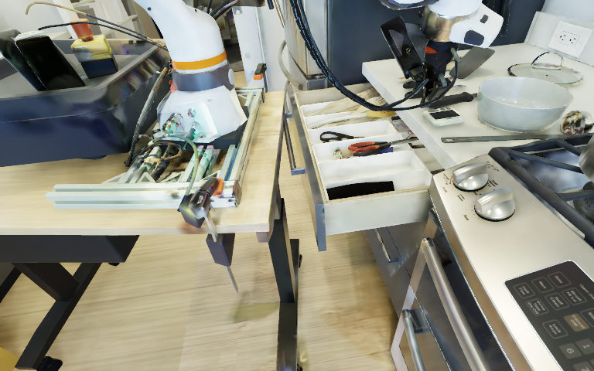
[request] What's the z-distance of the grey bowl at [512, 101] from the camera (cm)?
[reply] 73 cm
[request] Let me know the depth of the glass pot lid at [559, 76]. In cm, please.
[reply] 80 cm
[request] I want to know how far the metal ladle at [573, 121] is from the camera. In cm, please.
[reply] 61 cm
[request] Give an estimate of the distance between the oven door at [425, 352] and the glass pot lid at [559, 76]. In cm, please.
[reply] 85 cm
